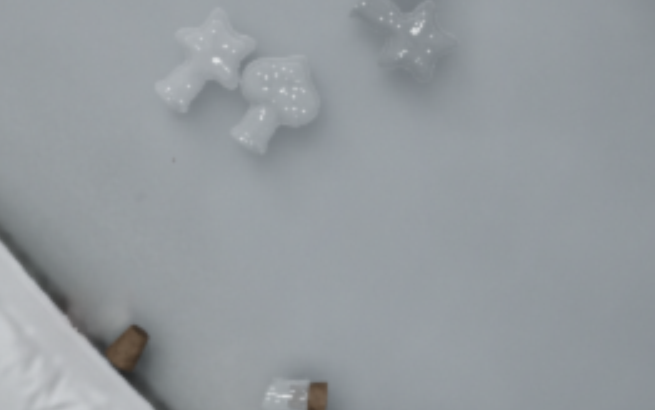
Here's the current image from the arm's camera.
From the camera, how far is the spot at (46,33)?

19.9 cm.

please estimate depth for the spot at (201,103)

20.3 cm.

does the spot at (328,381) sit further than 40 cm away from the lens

No.

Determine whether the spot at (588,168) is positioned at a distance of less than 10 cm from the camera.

No.

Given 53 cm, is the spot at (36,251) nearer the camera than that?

Yes.

